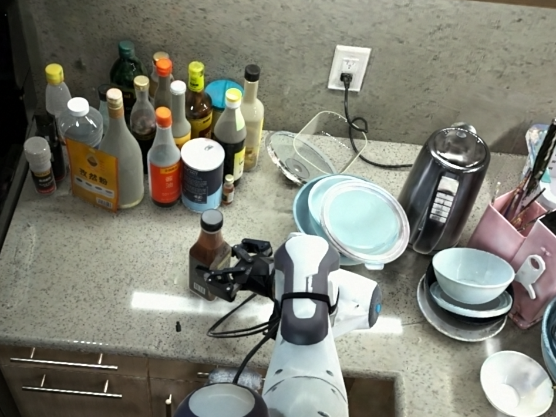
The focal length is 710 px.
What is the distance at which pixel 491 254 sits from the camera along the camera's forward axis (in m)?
1.405

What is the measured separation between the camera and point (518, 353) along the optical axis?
4.297ft

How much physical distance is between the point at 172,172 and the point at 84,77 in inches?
13.51

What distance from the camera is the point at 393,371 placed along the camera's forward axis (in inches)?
52.15

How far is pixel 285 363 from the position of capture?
87.5cm

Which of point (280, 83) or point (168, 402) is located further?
point (280, 83)

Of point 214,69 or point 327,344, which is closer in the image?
point 327,344

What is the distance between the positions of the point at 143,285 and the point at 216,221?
0.846 ft

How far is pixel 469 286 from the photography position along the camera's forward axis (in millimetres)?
1294

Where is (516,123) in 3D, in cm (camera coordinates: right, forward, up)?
(54.7, 165.1, 19.5)

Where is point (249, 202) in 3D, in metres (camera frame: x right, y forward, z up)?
(-0.063, 1.542, 0.013)

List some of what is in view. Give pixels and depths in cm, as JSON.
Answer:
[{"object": "bowl", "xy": [472, 286], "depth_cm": 129.2}, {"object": "oval light blue kitchenware", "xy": [359, 223], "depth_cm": 139.3}]

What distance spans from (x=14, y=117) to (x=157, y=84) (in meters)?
0.312

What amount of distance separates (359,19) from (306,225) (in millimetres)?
428

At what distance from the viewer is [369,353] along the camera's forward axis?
1341mm

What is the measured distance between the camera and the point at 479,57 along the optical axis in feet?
4.956

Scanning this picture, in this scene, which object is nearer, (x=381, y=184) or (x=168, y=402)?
(x=168, y=402)

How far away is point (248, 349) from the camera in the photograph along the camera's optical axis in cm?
131.7
